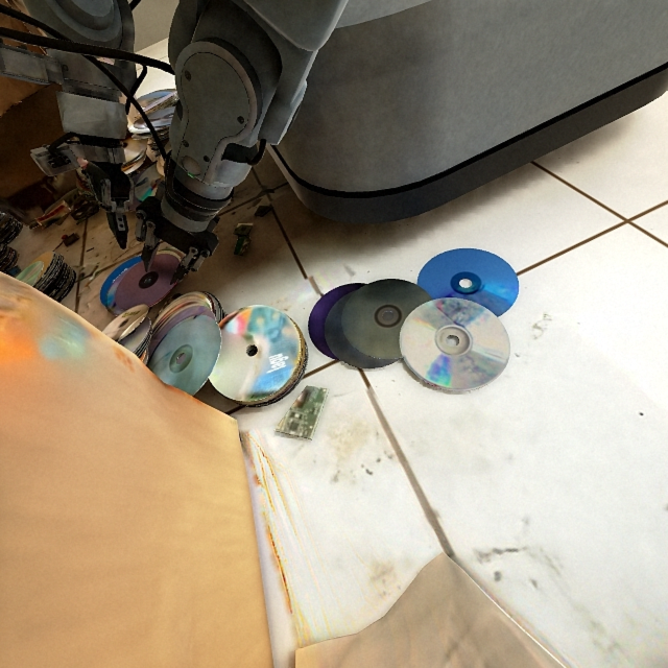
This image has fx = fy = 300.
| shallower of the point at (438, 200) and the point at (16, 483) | The point at (16, 483). |
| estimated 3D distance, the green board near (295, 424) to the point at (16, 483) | 9.7 inches. |
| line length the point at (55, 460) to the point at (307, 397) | 9.5 inches. |
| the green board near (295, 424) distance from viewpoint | 13.2 inches. |
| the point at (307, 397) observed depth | 13.7 inches. |
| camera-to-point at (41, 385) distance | 5.0 inches. |
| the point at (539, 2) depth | 10.2 inches. |
